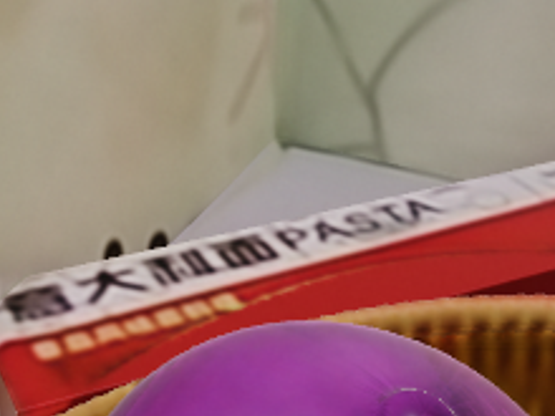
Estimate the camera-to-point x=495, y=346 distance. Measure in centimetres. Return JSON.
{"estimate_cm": 23.5}
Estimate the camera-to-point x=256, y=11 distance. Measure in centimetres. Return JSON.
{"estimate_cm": 44.2}
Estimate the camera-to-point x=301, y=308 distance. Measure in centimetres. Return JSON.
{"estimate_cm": 31.8}
